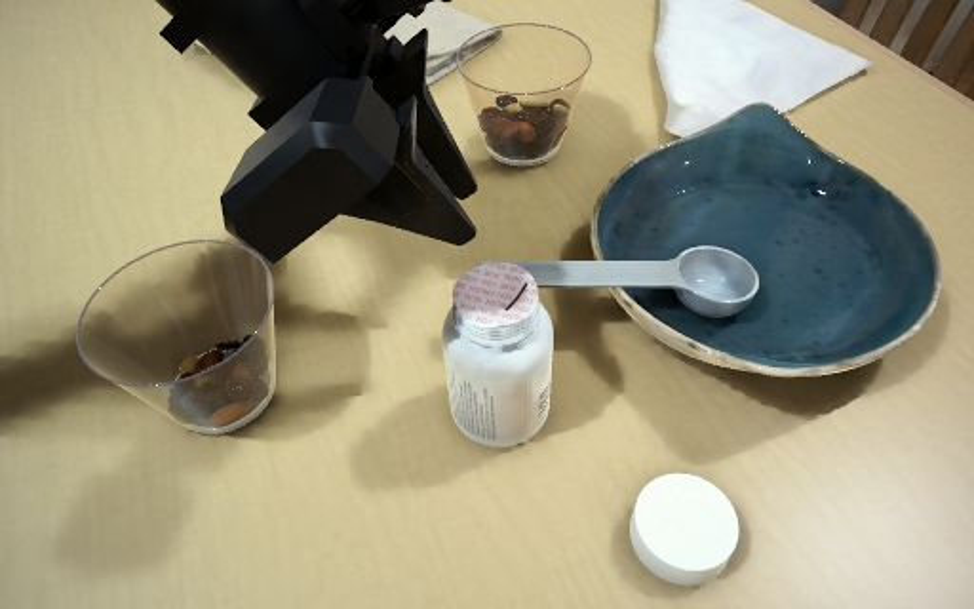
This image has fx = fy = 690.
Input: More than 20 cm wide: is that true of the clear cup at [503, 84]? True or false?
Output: False.
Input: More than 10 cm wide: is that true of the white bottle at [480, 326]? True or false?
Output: False.
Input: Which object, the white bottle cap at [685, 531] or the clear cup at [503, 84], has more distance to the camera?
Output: clear cup
